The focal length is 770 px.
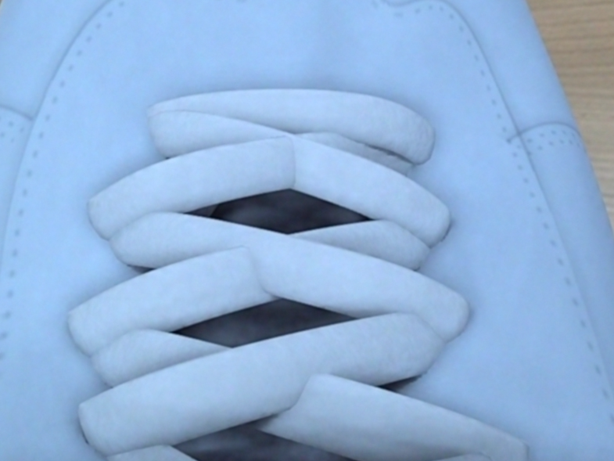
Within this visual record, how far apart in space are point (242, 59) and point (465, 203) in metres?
0.03

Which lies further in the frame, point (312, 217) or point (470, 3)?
point (470, 3)

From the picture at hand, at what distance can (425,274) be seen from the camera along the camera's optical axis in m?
0.09

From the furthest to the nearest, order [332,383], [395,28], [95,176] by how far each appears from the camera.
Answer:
1. [395,28]
2. [95,176]
3. [332,383]

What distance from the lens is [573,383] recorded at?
0.07 meters

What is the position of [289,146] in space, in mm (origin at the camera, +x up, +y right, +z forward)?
(9, -2, 85)

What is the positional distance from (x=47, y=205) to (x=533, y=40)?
78mm

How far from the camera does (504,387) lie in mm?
71

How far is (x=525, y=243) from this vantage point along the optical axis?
8.6 centimetres

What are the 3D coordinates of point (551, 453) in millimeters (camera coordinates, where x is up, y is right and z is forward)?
(-19, 21, 67)

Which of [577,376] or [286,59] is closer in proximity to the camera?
[577,376]

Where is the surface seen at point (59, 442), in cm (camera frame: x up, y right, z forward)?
(-1.8, -2.1, 6.3)

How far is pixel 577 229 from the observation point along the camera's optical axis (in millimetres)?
91

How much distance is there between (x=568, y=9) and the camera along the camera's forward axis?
0.25 metres

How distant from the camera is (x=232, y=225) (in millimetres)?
76

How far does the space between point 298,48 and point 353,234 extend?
0.102 feet

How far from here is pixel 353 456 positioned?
6.2 cm

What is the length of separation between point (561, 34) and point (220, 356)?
0.22m

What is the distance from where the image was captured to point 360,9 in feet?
0.35

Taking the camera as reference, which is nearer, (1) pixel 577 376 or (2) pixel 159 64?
(1) pixel 577 376

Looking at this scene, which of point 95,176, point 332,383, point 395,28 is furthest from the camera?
point 395,28

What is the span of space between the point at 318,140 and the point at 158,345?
1.24 inches
